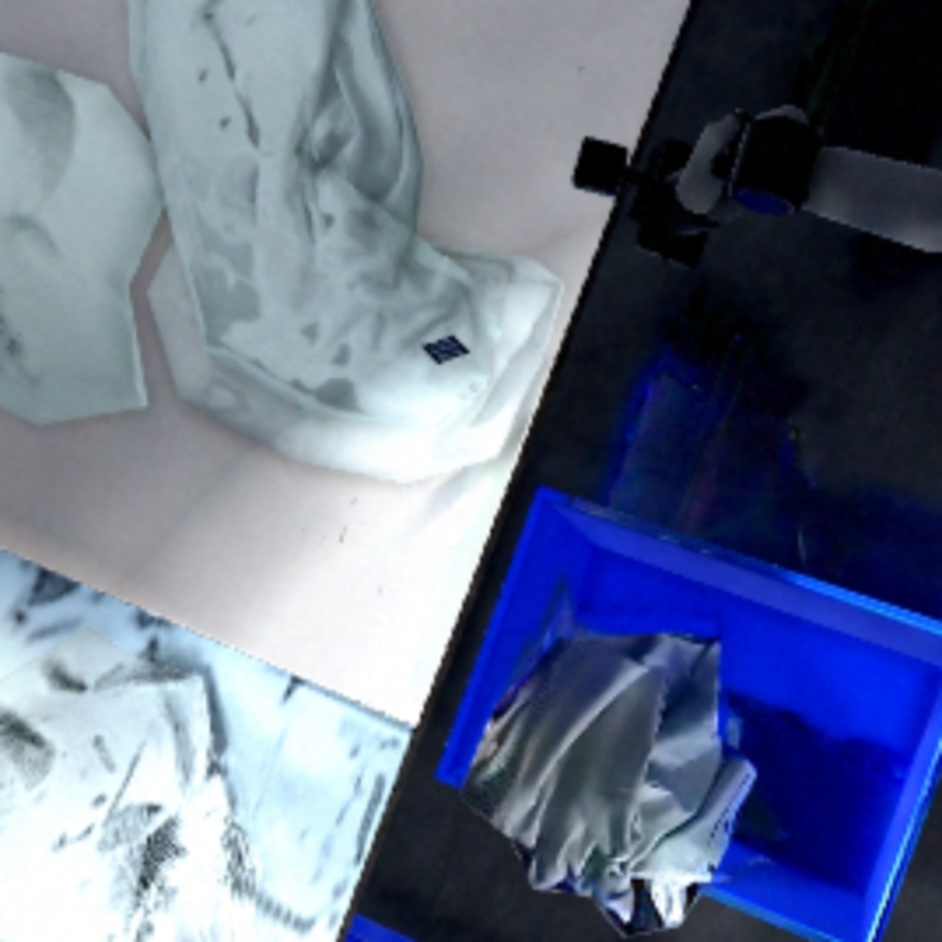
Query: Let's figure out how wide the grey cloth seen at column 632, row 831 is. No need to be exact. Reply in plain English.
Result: The grey cloth seen at column 632, row 831 has a width of 0.4m.
